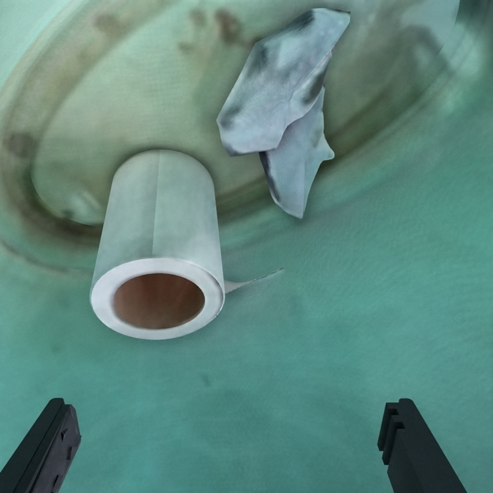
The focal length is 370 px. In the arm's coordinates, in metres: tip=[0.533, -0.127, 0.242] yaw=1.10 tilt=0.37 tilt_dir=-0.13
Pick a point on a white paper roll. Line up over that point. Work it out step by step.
White paper roll: pixel (178, 252)
Where the gripper would land: (200, 114)
Gap right in the picture ≈ -0.017 m
Gap up in the picture ≈ -0.022 m
Picture right, in the arm's axes = (cos(yaw), sin(yaw)) = (cos(1.10), sin(1.10)) = (0.454, 0.891)
Picture up, in the arm's axes = (-sin(yaw), cos(yaw)) = (-0.891, 0.454)
Move = gap right · picture right + gap up · picture up = -0.017 · (0.454, 0.891) + (-0.022) · (-0.891, 0.454) = (0.012, -0.025) m
Goal = tip + move = (0.533, -0.127) + (0.012, -0.025) = (0.545, -0.152) m
Distance to move = √(0.012² + (-0.025)²) = 0.028 m
Lined up to begin with (within 0.02 m)? 0.028 ≥ 0.02, so no
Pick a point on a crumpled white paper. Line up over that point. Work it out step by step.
Crumpled white paper: pixel (279, 66)
Where the gripper would land: (200, 114)
Gap right in the picture ≈ 0.041 m
Gap up in the picture ≈ 0.038 m
Picture right, in the arm's axes = (cos(yaw), sin(yaw)) = (cos(1.10), sin(1.10)) = (0.454, 0.891)
Picture up, in the arm's axes = (-sin(yaw), cos(yaw)) = (-0.891, 0.454)
Move = gap right · picture right + gap up · picture up = 0.041 · (0.454, 0.891) + 0.038 · (-0.891, 0.454) = (-0.015, 0.054) m
Goal = tip + move = (0.533, -0.127) + (-0.015, 0.054) = (0.518, -0.073) m
Distance to move = √((-0.015)² + 0.054²) = 0.056 m
Lined up to begin with (within 0.02 m)? 0.056 ≥ 0.02, so no
